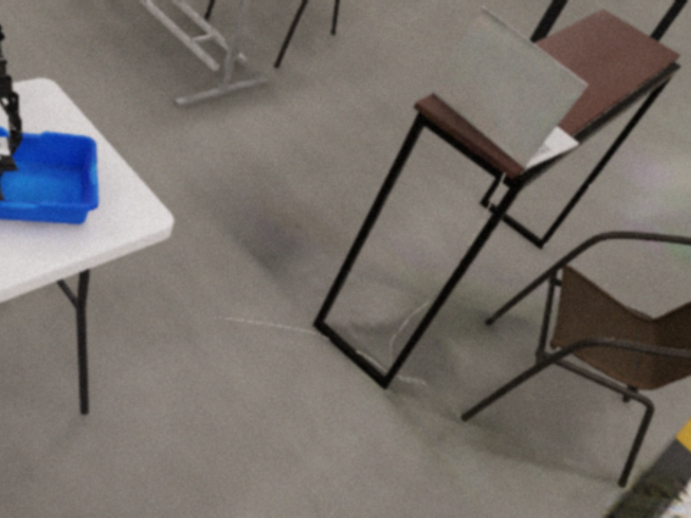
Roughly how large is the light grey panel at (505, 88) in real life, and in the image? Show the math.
Actual size ≈ 42.0 cm
Edge pixels: (455, 50), (578, 143)
Size in pixels = √((578 − 455)² + (143 − 50)²) = 154 px
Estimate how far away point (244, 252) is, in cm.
276.6
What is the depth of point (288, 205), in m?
3.010
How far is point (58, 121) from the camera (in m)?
1.841
